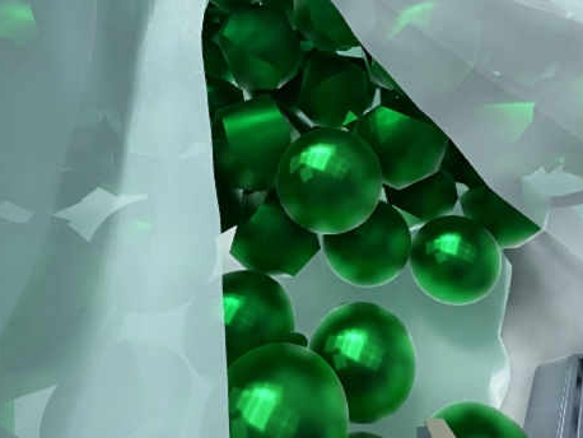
The spot at column 533, row 362 — depth? Roughly is fine.
5 in, roughly.

What is the depth value of the spot at column 306, row 96? Roughly is fine.
Roughly 6 in.

The spot at column 232, row 36 or the green bauble at column 335, row 189, which one's closer?
The nearer one is the green bauble at column 335, row 189.

The spot at column 368, row 149 — depth? Roughly is fine.
It's roughly 4 in from the lens.

Quick one: depth of the spot at column 469, row 423? Roughly is fine.
Depth: 4 in.

